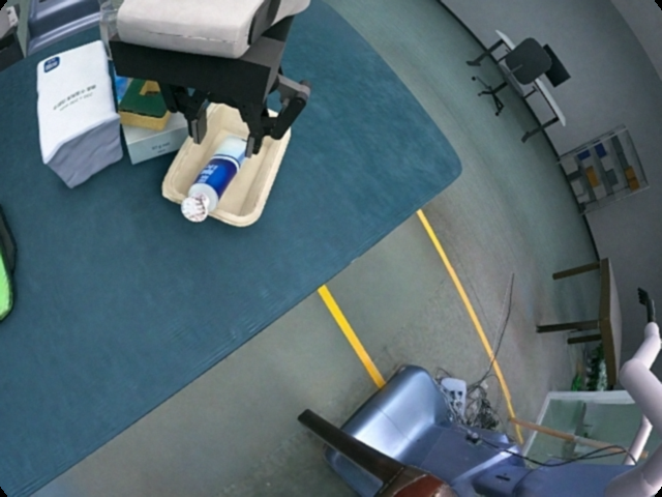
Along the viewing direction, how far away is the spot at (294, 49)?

522 mm

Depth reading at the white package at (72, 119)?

200 mm

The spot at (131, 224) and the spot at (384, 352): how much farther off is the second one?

981 mm

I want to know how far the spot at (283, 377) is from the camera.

1042 mm

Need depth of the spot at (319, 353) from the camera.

1138 mm

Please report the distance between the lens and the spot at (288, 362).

1068 mm

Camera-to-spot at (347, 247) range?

442 mm

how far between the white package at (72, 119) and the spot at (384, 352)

1379 mm

